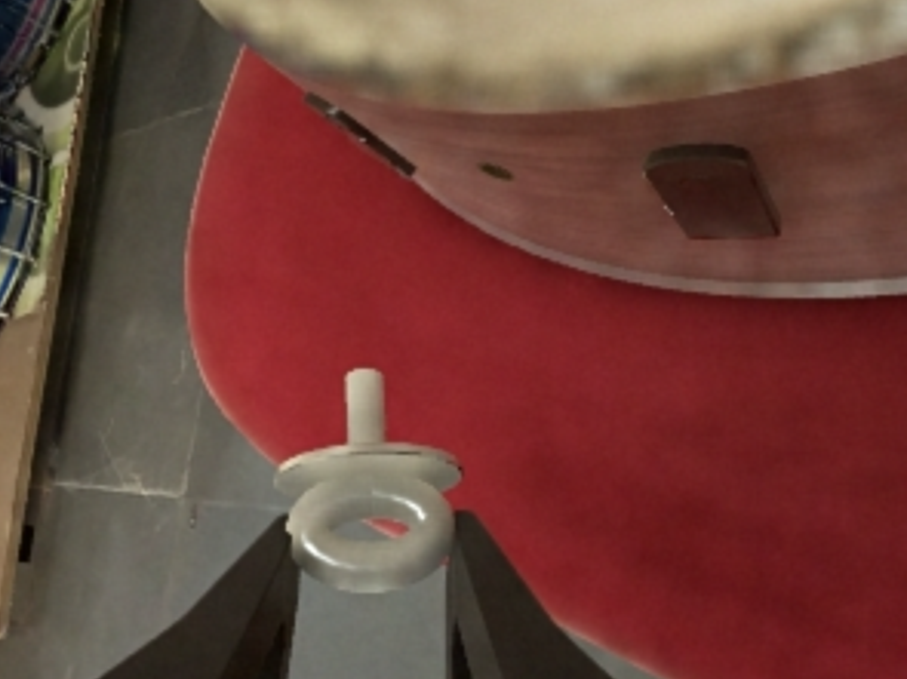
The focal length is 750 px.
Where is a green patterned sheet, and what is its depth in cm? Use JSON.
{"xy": [53, 84], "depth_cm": 125.2}
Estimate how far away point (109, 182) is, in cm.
123.2
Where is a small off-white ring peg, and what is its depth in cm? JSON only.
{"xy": [324, 490], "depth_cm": 10.5}
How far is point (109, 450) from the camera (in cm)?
102.6
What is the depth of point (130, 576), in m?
0.93
